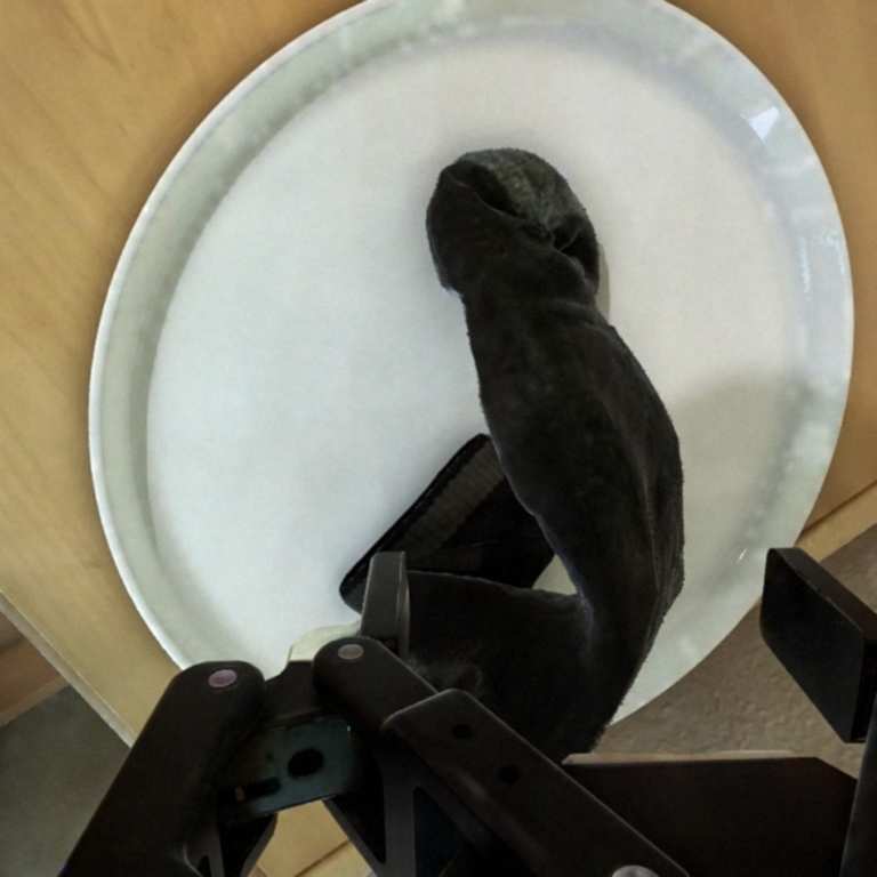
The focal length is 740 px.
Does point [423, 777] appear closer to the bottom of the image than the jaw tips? yes
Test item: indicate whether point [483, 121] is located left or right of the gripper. left
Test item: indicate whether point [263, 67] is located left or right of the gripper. left
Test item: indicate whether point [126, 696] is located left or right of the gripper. left
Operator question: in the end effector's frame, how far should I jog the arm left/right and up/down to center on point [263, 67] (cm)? left: 7.6, up: 11.4
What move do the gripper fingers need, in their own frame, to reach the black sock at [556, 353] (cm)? left: 0.4, up: 4.7, forward: 2.1
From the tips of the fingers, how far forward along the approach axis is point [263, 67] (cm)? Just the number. 4.5
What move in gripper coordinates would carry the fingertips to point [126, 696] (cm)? left: 13.6, down: 7.3, forward: 5.6
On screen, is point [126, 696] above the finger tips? no
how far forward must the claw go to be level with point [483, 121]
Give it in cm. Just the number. 8.0
